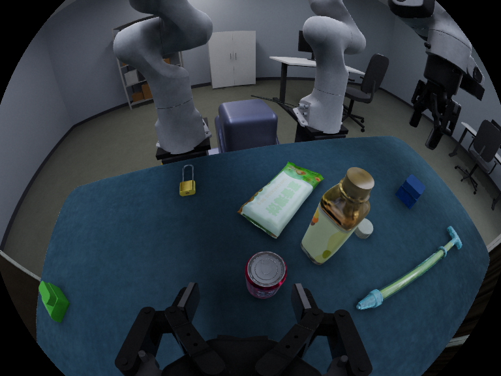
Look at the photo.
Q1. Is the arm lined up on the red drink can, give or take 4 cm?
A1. yes

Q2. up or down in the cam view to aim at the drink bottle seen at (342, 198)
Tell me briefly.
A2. Up, toward the drink bottle seen at (342, 198).

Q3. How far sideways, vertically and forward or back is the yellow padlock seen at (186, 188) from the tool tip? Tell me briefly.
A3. 14.0 cm left, 6.8 cm up and 24.8 cm forward.

